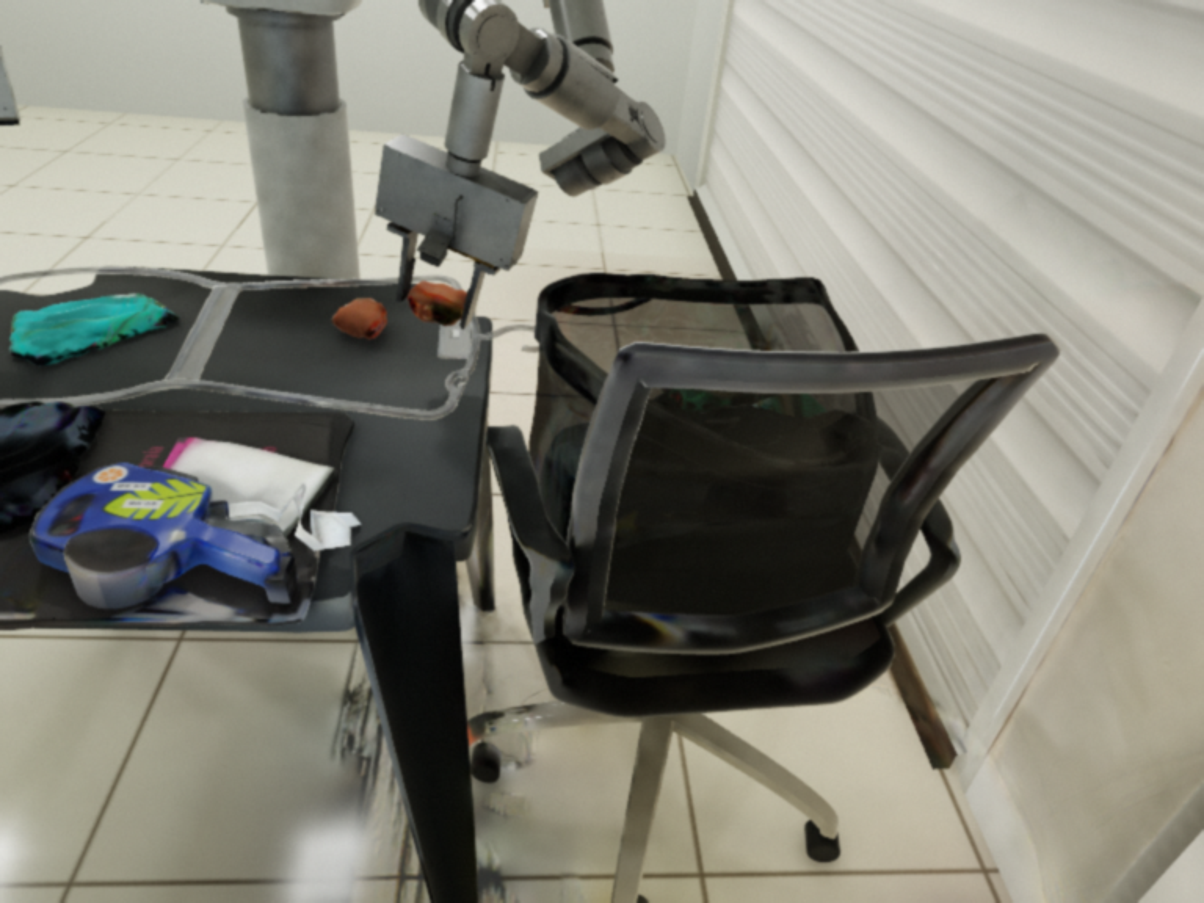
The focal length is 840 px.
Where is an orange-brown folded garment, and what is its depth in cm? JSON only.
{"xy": [422, 295], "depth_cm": 100.4}
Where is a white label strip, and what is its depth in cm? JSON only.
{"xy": [331, 530], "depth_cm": 78.3}
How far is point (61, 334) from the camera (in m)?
1.039
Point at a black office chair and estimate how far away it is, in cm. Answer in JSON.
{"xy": [748, 472], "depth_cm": 85.4}
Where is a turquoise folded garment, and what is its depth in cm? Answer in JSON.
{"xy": [138, 314], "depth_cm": 109.9}
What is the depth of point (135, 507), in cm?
75.9
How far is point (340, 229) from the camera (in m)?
1.435
